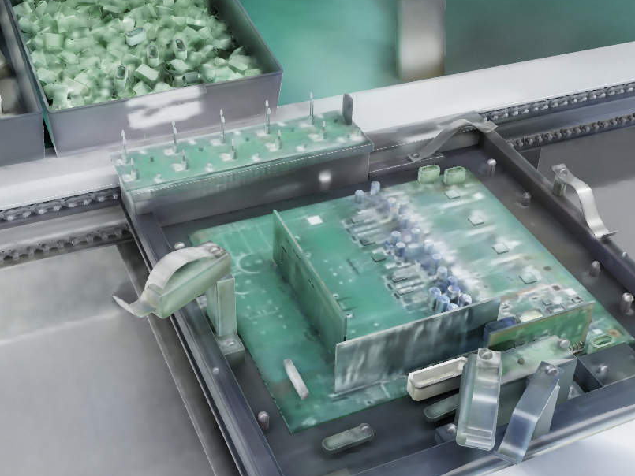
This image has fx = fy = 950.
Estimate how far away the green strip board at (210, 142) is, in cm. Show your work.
True size: about 16.4 cm
Edge pixels: (112, 163), (352, 113)
Apparent size = sqrt((352 - 112)^2 + (163 - 113)^2) = 245 px
Depth = focal length * true size / apparent size = 950 * 16.4 / 245 = 63.6 cm
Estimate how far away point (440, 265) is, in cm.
58.6
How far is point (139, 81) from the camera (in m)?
0.67
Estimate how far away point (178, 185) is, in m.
0.59
